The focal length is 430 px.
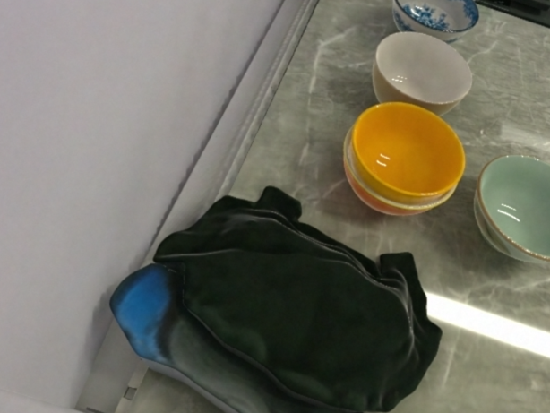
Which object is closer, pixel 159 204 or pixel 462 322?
pixel 462 322

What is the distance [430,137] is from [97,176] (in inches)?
12.67

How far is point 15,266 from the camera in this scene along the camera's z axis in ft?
0.688

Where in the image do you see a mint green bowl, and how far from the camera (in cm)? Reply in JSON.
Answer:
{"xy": [536, 221], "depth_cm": 44.3}

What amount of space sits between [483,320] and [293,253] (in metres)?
0.199

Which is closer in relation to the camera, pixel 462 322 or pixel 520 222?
pixel 462 322

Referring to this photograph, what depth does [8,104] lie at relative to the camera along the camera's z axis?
0.557 ft

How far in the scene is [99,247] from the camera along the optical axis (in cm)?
30.7

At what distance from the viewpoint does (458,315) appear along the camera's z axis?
0.398 m

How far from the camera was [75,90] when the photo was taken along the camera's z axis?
0.212m

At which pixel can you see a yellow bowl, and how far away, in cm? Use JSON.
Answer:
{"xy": [408, 172], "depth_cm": 44.5}

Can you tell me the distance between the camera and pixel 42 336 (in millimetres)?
260

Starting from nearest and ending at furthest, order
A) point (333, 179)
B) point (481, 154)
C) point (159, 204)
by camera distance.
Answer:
point (159, 204), point (333, 179), point (481, 154)

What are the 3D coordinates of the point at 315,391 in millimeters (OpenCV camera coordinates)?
(28, 128, 294)

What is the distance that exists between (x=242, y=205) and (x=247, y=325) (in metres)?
0.140

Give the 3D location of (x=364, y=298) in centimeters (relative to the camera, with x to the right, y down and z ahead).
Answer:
(7.4, 7.6, 34.9)

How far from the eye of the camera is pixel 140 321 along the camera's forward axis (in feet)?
1.029

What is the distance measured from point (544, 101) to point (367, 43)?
0.843 ft

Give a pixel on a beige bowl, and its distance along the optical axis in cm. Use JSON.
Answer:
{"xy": [428, 74], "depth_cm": 52.9}

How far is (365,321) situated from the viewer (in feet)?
1.114
